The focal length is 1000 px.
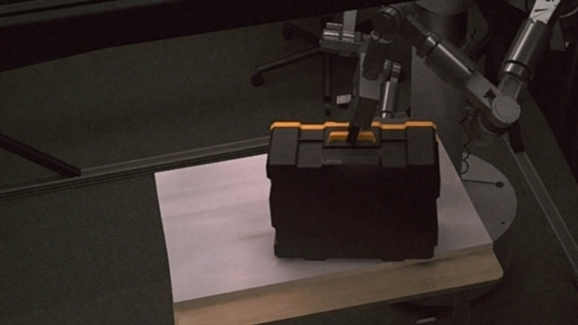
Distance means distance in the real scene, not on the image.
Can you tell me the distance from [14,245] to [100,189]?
38.5 centimetres

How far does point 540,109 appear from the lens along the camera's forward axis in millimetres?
3923

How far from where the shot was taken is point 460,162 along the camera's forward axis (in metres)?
3.014

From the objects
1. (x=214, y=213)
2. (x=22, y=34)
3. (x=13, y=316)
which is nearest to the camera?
(x=22, y=34)

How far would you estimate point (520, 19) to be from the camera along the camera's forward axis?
4.052 m

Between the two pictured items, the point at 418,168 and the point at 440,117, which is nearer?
the point at 418,168

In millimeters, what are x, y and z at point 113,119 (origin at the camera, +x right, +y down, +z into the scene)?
(-714, -173, 4057)

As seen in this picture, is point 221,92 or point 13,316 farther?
point 221,92

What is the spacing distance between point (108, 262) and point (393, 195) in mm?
1440

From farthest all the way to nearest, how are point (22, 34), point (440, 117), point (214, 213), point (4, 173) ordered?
1. point (4, 173)
2. point (440, 117)
3. point (214, 213)
4. point (22, 34)

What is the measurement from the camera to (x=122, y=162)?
3844 mm

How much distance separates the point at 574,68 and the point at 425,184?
1503 mm

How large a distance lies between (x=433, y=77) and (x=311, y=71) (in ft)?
4.938

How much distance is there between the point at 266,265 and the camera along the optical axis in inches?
96.73

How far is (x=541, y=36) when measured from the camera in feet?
7.231

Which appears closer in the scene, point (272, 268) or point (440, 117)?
point (272, 268)

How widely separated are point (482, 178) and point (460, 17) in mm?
723

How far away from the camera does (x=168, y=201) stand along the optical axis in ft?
8.733

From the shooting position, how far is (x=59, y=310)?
10.719 feet

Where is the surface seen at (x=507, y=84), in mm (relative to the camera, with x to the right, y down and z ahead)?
(477, -170, 2177)

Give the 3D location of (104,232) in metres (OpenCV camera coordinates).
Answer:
(-0.653, 0.250, 3.541)

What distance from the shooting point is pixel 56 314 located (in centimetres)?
325.5

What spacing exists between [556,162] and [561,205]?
23.2 centimetres
